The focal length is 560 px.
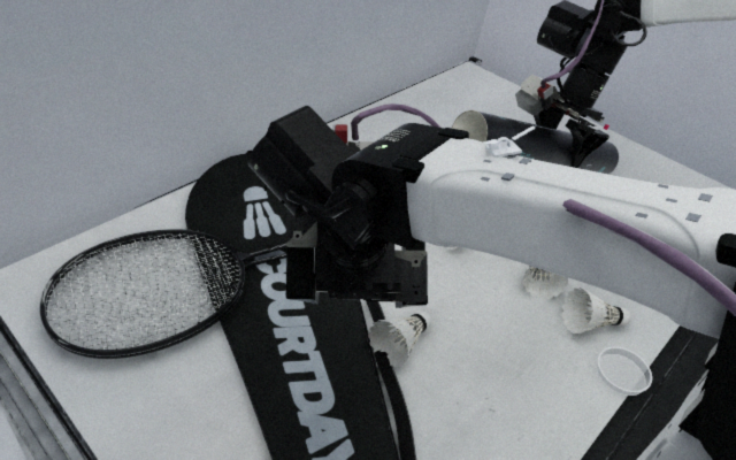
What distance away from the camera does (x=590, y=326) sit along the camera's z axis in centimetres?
75.5

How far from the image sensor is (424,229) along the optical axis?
0.355 metres

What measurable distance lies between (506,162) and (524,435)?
1.478 feet

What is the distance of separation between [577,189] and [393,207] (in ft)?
0.371

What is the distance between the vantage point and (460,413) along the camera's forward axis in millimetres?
682

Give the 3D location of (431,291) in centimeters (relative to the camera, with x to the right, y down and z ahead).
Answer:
(9.3, 9.0, 82.1)

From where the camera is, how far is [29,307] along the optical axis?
29.12 inches

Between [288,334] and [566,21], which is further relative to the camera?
[566,21]

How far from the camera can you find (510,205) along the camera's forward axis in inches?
12.36

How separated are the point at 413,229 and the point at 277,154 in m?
0.136

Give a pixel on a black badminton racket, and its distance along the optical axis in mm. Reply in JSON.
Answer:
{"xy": [240, 257], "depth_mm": 803}

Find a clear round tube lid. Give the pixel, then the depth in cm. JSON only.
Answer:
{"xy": [633, 375], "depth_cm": 74.3}

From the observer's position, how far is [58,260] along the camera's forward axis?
0.803m

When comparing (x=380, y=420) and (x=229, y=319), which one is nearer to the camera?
(x=380, y=420)

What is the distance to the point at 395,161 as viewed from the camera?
0.350m

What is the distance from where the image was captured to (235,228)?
2.846ft

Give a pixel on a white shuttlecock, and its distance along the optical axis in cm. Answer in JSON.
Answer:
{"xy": [399, 352], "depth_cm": 73.4}

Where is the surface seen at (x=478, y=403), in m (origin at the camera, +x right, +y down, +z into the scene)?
(0.137, 0.213, 0.694)

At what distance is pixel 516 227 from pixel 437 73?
1.099m

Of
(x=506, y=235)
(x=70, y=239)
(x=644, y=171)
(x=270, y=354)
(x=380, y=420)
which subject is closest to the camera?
(x=506, y=235)
